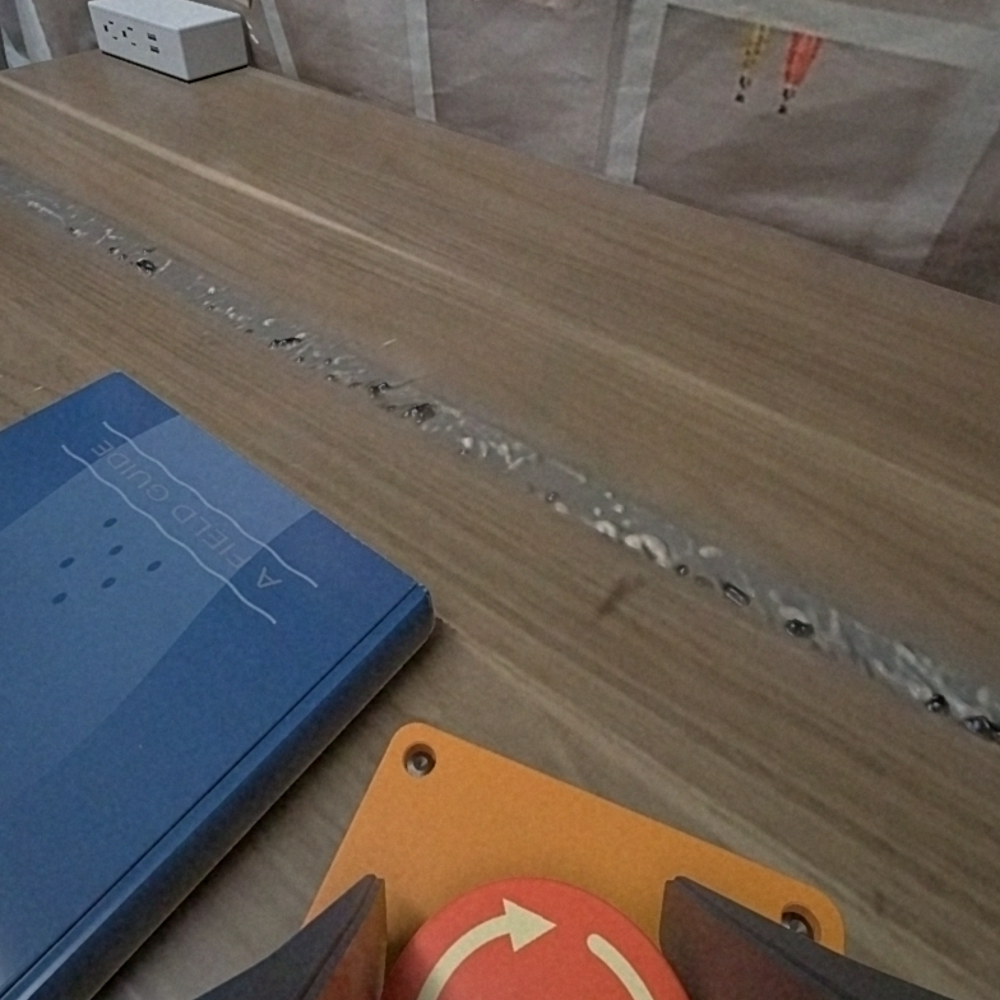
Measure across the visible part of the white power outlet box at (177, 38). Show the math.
Real span ≈ 15.3 cm
Endpoints: (90, 16), (247, 57)
Apparent span = √((247 − 90)² + (57 − 16)²) = 162 px
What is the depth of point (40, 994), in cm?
14.9
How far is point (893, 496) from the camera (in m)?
0.289
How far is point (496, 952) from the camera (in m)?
0.089
